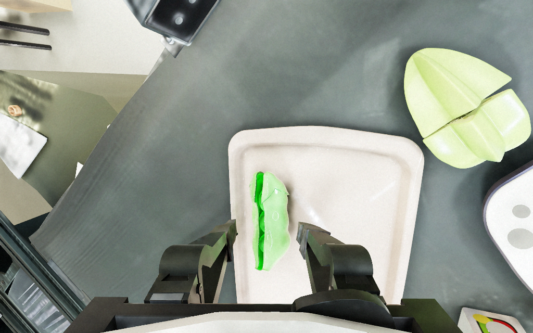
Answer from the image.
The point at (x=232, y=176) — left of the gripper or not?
yes

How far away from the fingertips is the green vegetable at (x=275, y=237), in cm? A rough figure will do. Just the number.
2

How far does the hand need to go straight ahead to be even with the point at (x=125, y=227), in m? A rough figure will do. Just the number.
0.10

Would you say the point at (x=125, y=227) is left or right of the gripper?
left

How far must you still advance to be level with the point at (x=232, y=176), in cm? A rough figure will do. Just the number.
3

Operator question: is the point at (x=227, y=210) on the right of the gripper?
no

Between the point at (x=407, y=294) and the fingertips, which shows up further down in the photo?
the point at (x=407, y=294)

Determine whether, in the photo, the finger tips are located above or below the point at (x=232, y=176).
below

